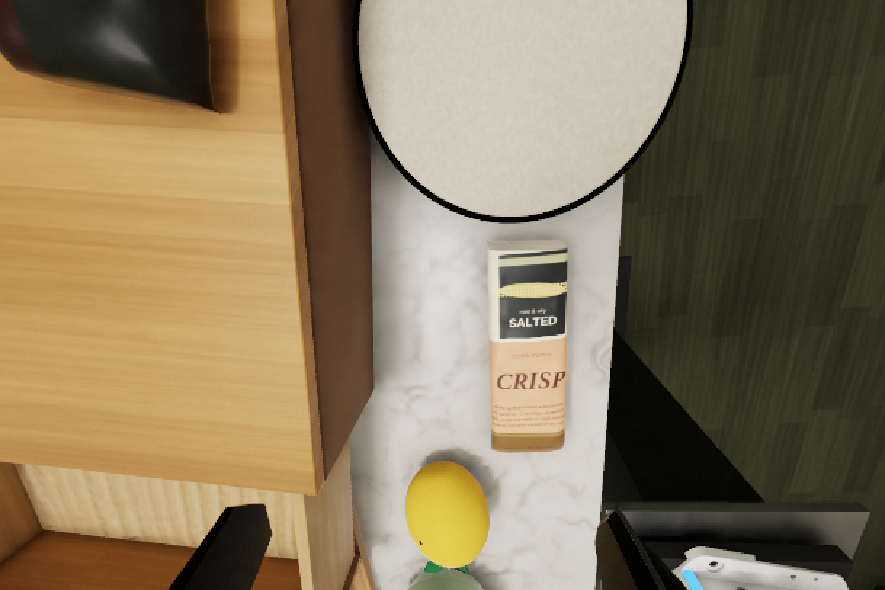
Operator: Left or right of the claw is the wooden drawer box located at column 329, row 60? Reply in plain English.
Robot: I'm going with left.
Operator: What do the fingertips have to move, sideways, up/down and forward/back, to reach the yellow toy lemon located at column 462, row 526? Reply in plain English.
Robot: Head 1.3 centimetres to the right, 20.2 centimetres down and 15.4 centimetres forward.
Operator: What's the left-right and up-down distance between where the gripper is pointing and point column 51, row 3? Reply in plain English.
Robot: Shift it 12.4 centimetres to the left and 13.9 centimetres up.
